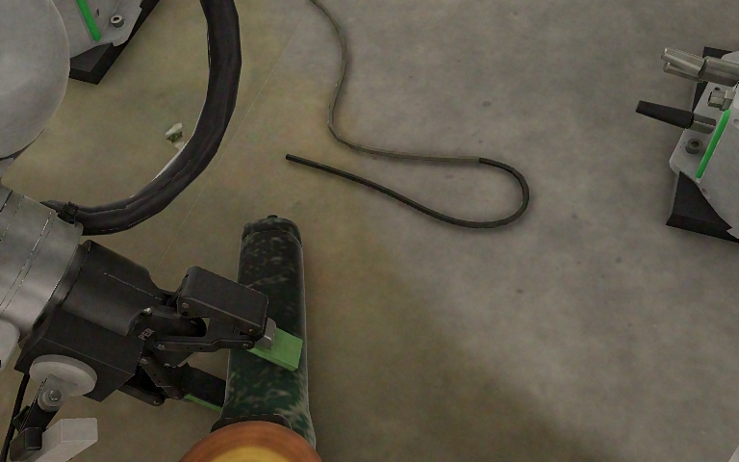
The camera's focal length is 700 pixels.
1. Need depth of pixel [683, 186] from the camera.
23.9 inches
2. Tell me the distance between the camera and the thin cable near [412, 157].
26.4 inches
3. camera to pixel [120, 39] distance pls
30.5 inches
